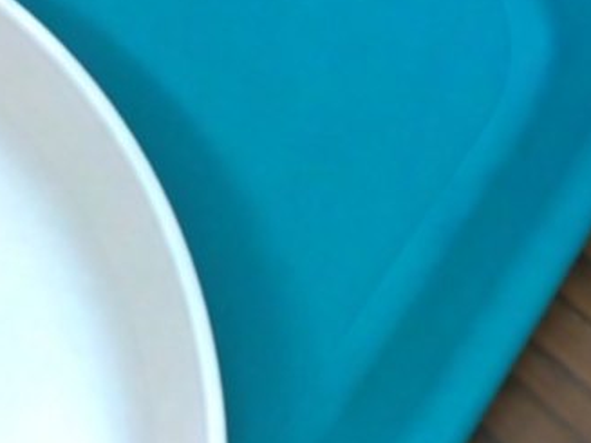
point (572, 275) z distance from camera	7.2 in.
camera depth of point (351, 395)	6.4 in.
point (170, 75) ↔ point (373, 179) distance	1.4 in.
distance camera to point (373, 179)	7.2 in.
point (56, 348) vs point (170, 75) nearer	Point (56, 348).
distance from camera to point (490, 375)	6.0 in.
d(point (351, 395), point (483, 250))	1.1 in.
